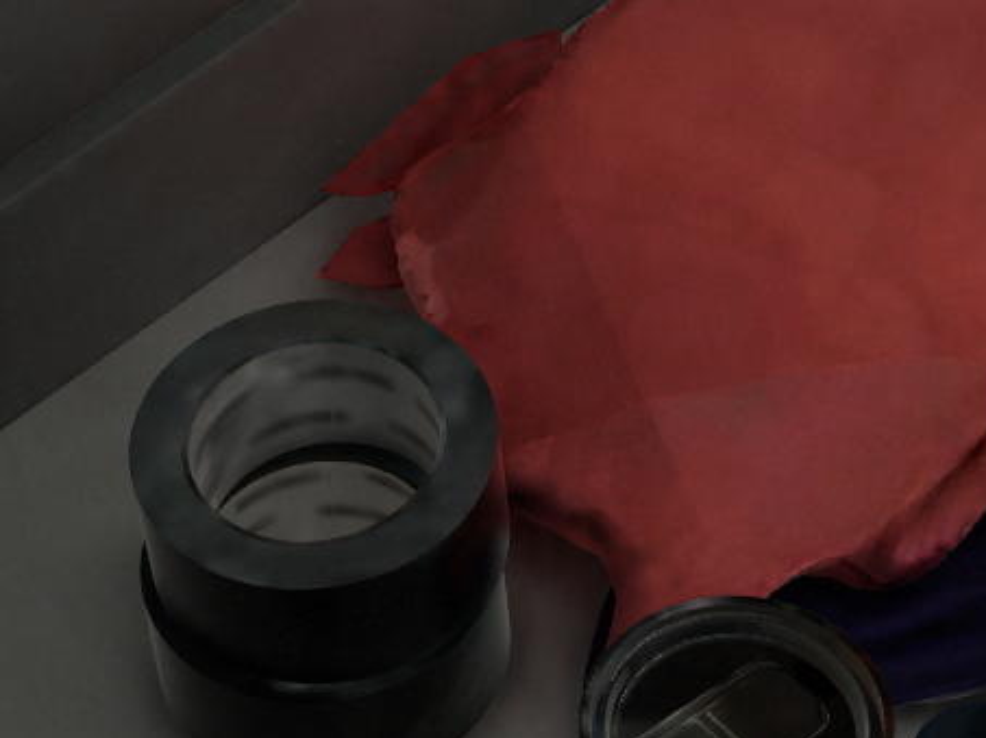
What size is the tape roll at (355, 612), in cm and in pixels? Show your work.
True size ≈ 12.3 cm
Opposite edges: (285, 302), (360, 679)
Size in the image = √((360 − 285)² + (679 − 302)²) = 384 px
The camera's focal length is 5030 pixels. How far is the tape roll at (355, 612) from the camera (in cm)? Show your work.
Distance from the camera = focal length × true size / size in the image = 5030 × 12.3 / 384 = 161.1 cm
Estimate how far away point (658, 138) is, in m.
1.67
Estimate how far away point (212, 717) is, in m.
1.58
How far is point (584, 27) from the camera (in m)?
1.69
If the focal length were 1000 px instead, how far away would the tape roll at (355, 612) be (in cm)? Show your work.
Distance from the camera = focal length × true size / size in the image = 1000 × 12.3 / 384 = 32.0 cm
